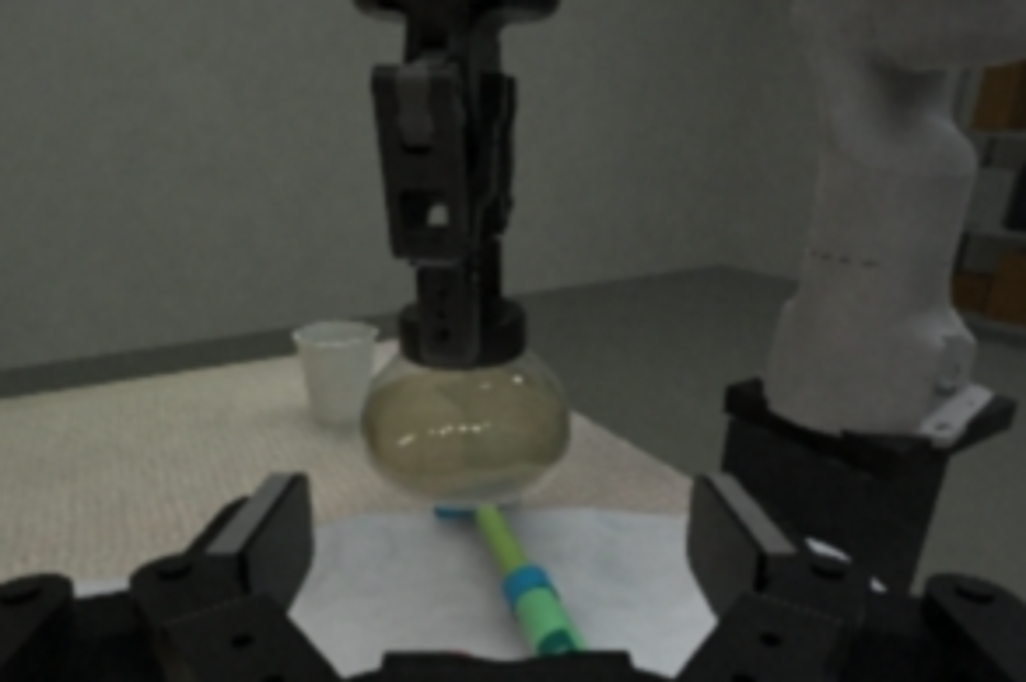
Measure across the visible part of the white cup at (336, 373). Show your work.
Physical size ≈ 10.4 cm
Edge pixels: (336, 321), (336, 430)
Size in the image = 430 − 321 = 109 px
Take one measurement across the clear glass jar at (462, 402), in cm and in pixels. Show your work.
Physical size ≈ 8.6 cm
Edge pixels: (360, 413), (563, 392)
Size in the image = √((563 − 360)² + (413 − 392)²) = 204 px
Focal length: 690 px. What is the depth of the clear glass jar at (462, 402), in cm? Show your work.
Depth = focal length × physical size / size in the image = 690 × 8.6 / 204 = 29.1 cm
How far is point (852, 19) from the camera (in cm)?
51.8
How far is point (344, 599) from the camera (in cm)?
39.6
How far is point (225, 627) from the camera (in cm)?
8.0
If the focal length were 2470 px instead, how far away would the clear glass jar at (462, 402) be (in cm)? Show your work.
Depth = focal length × physical size / size in the image = 2470 × 8.6 / 204 = 104.1 cm
